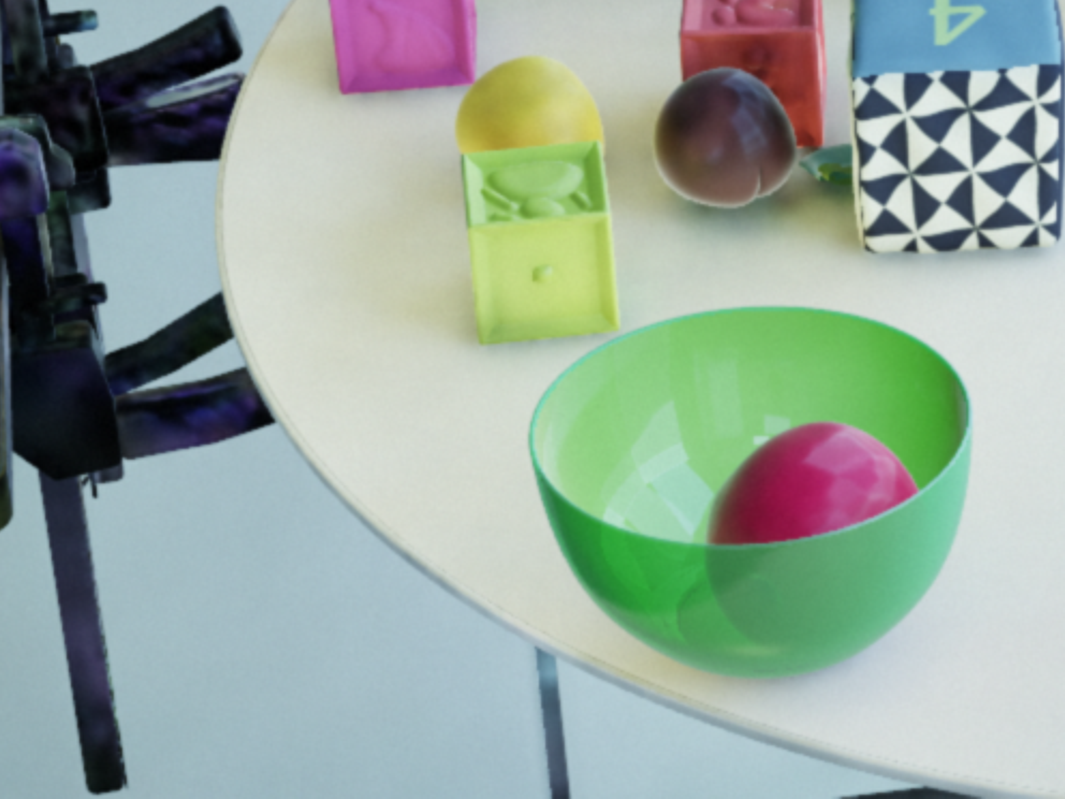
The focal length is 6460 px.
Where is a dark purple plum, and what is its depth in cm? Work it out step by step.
Pixel: (733, 121)
Edge pixels: (652, 137), (796, 137)
Size in pixels = 796 - 652 = 144 px
True size ≈ 5.5 cm
Distance from the camera = focal length * true size / size in pixels = 6460 * 5.5 / 144 = 246.7 cm
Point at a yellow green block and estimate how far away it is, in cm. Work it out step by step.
Pixel: (546, 190)
Edge pixels: (530, 146), (549, 337)
Size in pixels = sqrt((549 - 530)^2 + (337 - 146)^2) = 192 px
True size ≈ 7.4 cm
Distance from the camera = focal length * true size / size in pixels = 6460 * 7.4 / 192 = 249.0 cm
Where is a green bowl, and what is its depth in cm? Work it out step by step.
Pixel: (690, 402)
Edge pixels: (539, 491), (965, 491)
Size in pixels = 965 - 539 = 426 px
True size ≈ 14.5 cm
Distance from the camera = focal length * true size / size in pixels = 6460 * 14.5 / 426 = 219.9 cm
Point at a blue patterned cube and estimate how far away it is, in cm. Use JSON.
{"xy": [924, 99], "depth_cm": 242.7}
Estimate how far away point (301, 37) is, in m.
2.65
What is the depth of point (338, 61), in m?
2.60
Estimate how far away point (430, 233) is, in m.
2.51
